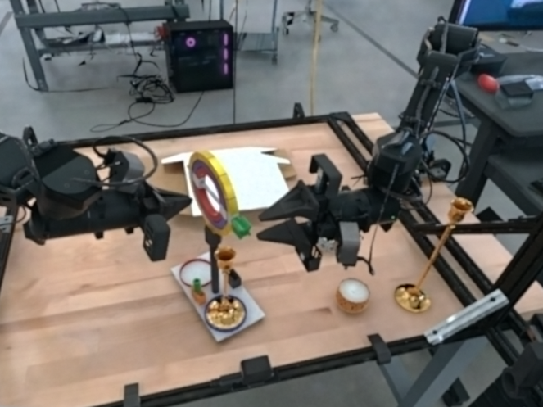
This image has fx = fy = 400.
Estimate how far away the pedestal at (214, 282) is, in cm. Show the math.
Real span ~ 9.9 cm
Edge pixels: (188, 297), (235, 271)
Span in pixels = sqrt((235 - 188)**2 + (297 - 271)**2) = 54 px
Depth = focal length * real span / span in pixels = 400 * 9.9 / 54 = 73.3 cm
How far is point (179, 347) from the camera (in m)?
0.688
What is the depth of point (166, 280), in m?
0.789
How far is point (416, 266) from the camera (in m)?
0.832
